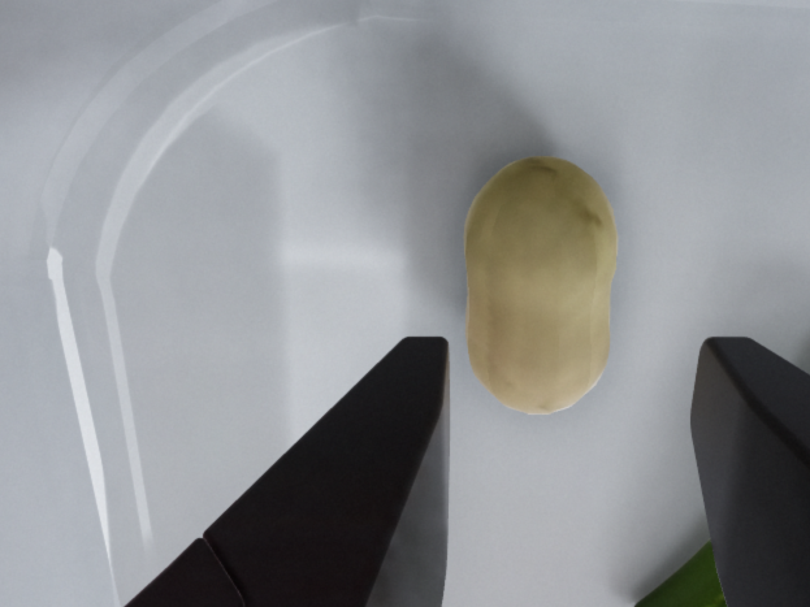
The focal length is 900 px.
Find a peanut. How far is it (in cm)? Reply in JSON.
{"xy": [536, 220], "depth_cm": 9.0}
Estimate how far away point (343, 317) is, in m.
0.11
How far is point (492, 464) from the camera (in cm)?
12.4
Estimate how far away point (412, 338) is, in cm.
8.0
